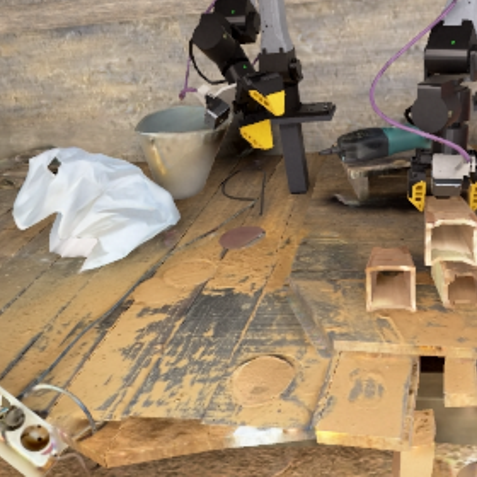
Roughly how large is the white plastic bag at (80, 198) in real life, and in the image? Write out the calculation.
Actual size ≈ 28.6 cm
Edges: (29, 159), (141, 245)
Size in the image = √((141 − 29)² + (245 − 159)²) = 141 px
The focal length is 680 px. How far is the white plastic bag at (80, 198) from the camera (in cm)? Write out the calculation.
Distance from the camera = focal length × actual size ÷ size in the image = 680 × 28.6 ÷ 141 = 137.9 cm
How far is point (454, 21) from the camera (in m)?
1.033
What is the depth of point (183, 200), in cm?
167.0
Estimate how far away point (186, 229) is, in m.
1.515
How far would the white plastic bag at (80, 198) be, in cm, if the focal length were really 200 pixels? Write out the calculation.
Distance from the camera = focal length × actual size ÷ size in the image = 200 × 28.6 ÷ 141 = 40.6 cm
